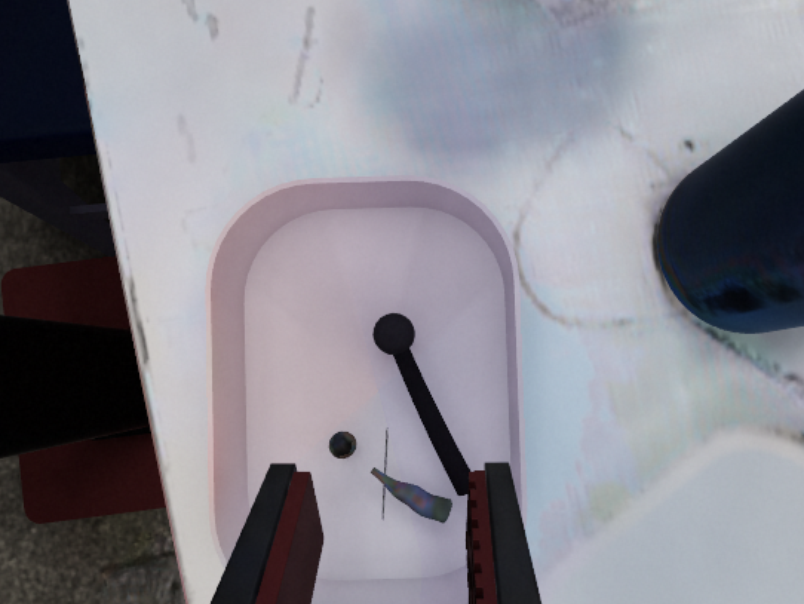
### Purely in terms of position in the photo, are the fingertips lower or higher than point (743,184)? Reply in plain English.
The fingertips are lower in the photo.

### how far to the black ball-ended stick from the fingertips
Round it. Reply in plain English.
It's 8 cm.

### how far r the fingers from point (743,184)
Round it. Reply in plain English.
approx 12 cm

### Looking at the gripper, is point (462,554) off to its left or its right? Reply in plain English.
I'm going with right.

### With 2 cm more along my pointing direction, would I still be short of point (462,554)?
yes

